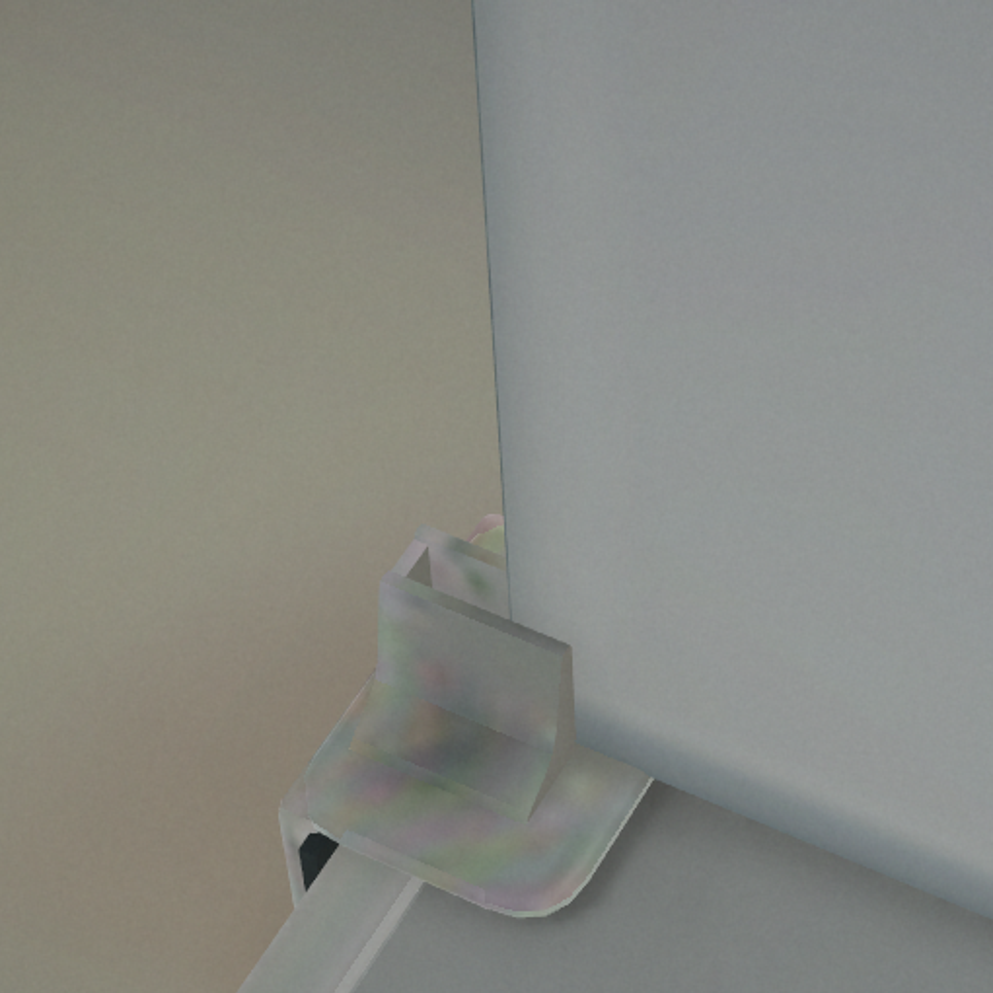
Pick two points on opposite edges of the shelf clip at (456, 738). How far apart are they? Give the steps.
Real span: about 3.8 cm
Endpoints: (356, 693), (628, 816)
Span in pixels = sqrt((628 - 356)^2 + (816 - 693)^2) = 299 px
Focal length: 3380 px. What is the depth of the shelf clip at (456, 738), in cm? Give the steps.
Distance = focal length * real span / span in pixels = 3380 * 3.8 / 299 = 43.0 cm
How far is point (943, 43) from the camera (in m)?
0.30
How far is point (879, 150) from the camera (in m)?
0.31
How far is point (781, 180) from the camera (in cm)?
31.9
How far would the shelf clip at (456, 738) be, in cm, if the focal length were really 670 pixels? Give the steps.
Distance = focal length * real span / span in pixels = 670 * 3.8 / 299 = 8.5 cm
